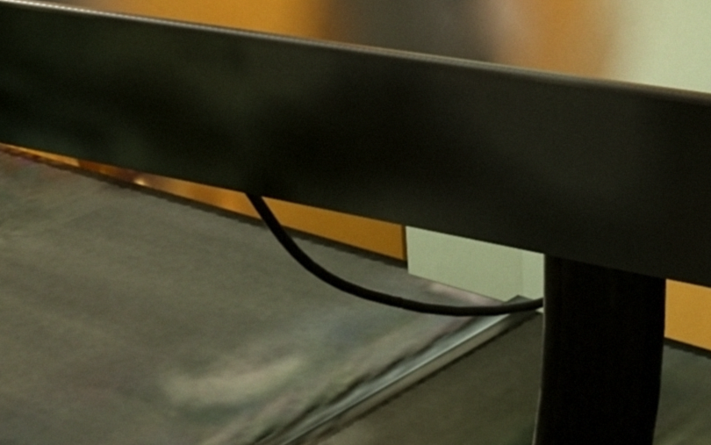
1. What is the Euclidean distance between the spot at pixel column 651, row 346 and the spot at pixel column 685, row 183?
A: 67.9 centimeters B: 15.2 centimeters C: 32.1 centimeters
B
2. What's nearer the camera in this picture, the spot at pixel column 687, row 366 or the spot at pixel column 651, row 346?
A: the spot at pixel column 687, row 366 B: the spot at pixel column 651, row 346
B
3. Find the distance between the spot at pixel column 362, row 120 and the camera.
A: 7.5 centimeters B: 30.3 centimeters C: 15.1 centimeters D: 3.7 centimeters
C
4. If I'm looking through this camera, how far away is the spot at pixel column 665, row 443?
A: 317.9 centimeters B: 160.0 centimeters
B
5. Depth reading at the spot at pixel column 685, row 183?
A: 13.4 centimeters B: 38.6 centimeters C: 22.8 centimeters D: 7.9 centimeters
A
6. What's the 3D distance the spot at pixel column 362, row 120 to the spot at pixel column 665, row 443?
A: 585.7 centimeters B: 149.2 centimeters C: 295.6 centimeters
B
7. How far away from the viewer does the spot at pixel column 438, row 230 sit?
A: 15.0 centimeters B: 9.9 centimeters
A
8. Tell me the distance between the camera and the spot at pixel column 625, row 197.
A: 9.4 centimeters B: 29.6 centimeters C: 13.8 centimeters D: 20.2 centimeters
C
